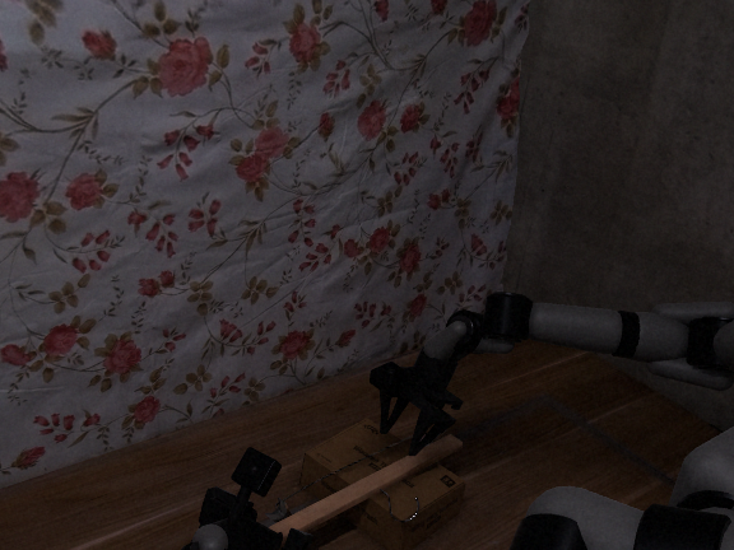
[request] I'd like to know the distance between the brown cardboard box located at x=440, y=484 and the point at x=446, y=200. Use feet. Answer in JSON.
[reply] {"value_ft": 2.0}
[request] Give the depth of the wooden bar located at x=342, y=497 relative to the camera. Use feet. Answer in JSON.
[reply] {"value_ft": 3.9}
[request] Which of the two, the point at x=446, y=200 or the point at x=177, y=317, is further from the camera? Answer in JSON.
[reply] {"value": "point at x=446, y=200"}
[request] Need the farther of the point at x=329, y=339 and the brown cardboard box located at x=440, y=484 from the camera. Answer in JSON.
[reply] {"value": "point at x=329, y=339"}
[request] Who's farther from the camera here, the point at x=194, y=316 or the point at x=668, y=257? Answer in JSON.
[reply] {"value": "point at x=668, y=257"}
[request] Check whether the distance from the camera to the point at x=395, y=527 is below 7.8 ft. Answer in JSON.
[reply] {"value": true}
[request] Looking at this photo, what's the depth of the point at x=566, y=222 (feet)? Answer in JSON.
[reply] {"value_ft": 5.9}
